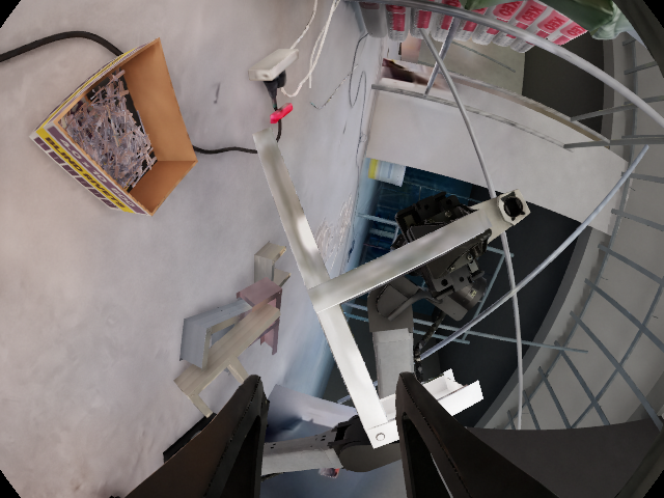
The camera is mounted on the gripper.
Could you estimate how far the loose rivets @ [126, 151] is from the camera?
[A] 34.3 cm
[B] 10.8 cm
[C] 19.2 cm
[C] 19.2 cm

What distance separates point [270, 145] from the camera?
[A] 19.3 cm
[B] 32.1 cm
[A] 19.3 cm

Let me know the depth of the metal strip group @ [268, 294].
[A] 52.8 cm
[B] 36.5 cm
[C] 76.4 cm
[A] 52.8 cm

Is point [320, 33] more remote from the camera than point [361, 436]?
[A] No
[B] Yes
[B] Yes

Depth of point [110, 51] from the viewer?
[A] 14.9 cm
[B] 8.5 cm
[A] 14.9 cm

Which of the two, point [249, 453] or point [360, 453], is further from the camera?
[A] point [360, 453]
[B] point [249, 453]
[A] point [360, 453]

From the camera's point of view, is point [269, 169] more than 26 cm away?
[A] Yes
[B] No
[B] No

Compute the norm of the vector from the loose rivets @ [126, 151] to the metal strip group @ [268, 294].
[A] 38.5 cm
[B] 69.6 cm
[A] 38.5 cm

